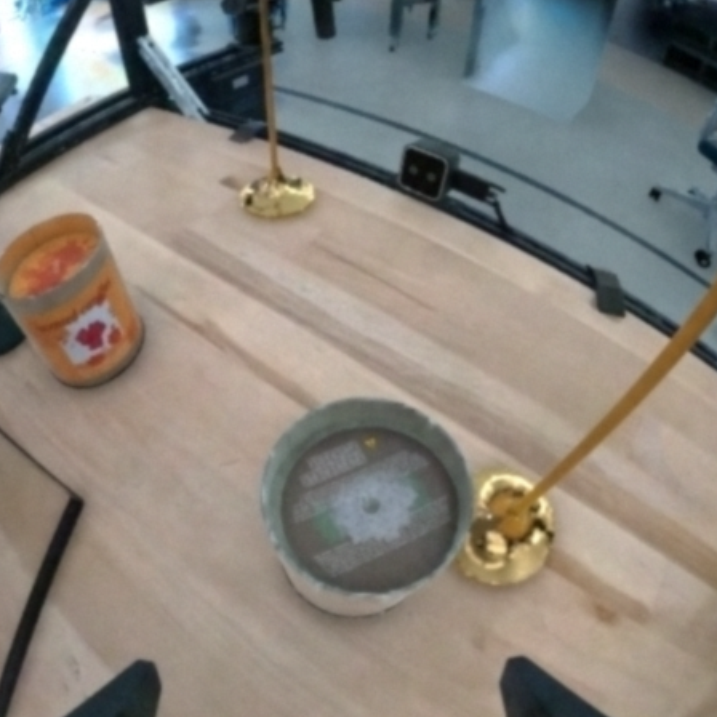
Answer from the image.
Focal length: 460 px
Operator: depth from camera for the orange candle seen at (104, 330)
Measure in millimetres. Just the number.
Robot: 249
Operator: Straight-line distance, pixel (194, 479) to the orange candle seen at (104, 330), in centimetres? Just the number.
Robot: 10.5
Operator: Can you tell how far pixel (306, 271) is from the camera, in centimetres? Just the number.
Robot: 34.5
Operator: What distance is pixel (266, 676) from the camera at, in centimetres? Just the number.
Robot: 18.5
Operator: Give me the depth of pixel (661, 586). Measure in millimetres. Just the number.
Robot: 216
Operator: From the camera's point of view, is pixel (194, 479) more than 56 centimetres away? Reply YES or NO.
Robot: NO
